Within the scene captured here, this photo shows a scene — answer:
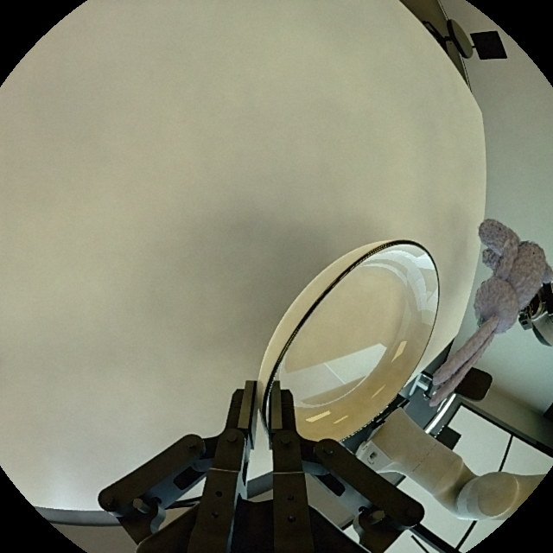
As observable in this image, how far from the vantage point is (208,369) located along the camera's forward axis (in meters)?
0.17

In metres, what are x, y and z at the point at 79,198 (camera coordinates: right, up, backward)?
(-0.112, 0.044, -0.092)

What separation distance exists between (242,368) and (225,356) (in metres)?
0.02

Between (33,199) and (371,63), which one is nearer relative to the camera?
(33,199)

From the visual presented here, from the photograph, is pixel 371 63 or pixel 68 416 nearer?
pixel 68 416

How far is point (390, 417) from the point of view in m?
0.42

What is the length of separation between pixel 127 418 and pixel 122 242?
0.476 ft

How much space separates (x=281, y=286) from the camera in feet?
0.59

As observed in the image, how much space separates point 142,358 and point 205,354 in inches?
1.89

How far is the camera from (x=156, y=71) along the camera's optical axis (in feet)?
0.29

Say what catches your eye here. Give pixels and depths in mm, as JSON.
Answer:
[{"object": "purple rabbit doll", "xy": [502, 290], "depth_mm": 241}, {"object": "white plate", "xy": [352, 349], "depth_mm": 174}]

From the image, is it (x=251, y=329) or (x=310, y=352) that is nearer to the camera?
(x=310, y=352)

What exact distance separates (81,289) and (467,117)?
0.75m

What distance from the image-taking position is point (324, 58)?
136mm

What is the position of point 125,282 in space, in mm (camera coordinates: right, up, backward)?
(-92, -3, -120)

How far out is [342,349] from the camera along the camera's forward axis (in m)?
0.17

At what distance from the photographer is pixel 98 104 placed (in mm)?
78

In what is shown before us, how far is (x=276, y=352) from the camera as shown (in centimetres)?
10.3
